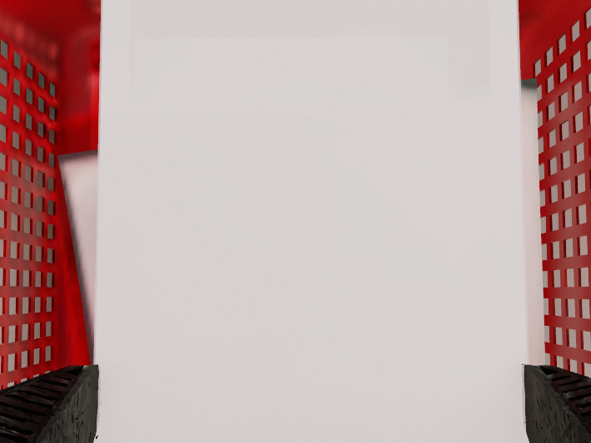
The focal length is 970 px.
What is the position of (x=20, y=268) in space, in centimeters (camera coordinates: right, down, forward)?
(-7.6, 1.3, 26.8)

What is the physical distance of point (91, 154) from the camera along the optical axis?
0.273 m

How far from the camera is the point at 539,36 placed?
0.944 feet

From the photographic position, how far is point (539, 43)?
288 millimetres

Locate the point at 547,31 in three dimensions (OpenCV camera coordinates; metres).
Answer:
(0.074, -0.056, 0.282)

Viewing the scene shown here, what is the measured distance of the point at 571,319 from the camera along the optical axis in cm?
26.8

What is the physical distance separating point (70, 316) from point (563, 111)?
0.159m

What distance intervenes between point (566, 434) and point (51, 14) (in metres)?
0.191

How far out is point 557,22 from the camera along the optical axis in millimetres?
275

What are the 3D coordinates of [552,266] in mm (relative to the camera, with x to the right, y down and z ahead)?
(74, 13, 281)

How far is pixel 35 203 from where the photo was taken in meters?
0.279

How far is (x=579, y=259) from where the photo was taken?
0.858 ft

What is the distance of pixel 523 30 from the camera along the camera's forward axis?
0.971 feet

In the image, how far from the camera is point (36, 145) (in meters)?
0.279

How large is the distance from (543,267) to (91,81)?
0.494ft
